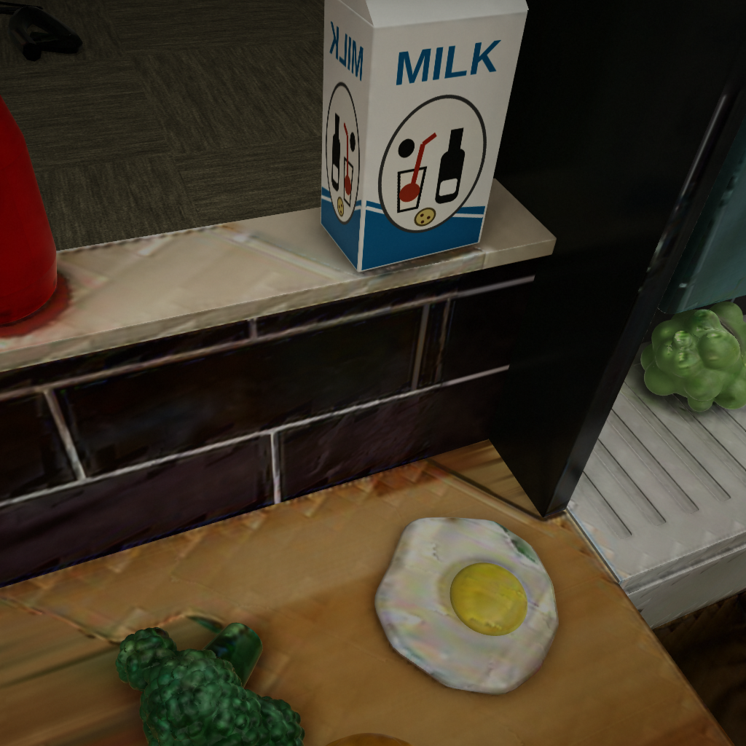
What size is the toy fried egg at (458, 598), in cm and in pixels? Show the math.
Actual size: about 6.6 cm
Opposite edges: (387, 568), (553, 639)
Apparent size = sqrt((553 - 387)^2 + (639 - 568)^2) = 181 px
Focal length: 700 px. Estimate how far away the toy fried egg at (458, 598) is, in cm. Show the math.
Distance from the camera = focal length * actual size / apparent size = 700 * 6.6 / 181 = 25.5 cm
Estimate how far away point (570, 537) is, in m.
0.29
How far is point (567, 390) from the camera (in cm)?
26.1
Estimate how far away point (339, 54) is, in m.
0.19
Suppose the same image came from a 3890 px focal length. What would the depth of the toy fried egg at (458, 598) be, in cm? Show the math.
Distance from the camera = focal length * actual size / apparent size = 3890 * 6.6 / 181 = 141.8 cm
